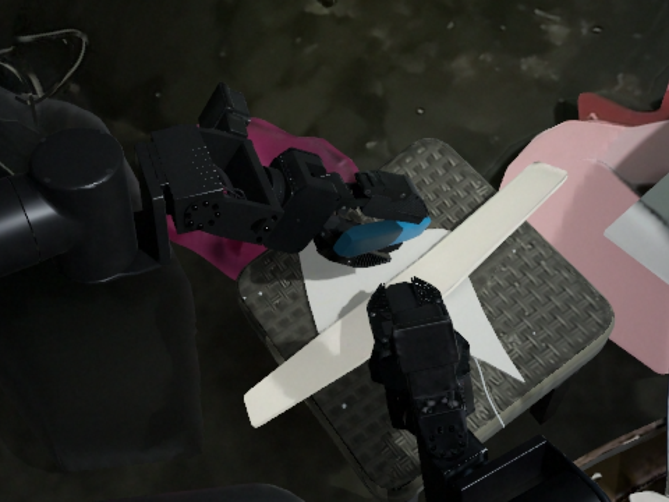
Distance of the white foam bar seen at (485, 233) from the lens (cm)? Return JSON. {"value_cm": 104.8}
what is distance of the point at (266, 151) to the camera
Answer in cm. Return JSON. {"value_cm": 154.3}
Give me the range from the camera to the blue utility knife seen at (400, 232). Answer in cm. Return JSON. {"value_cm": 94.4}
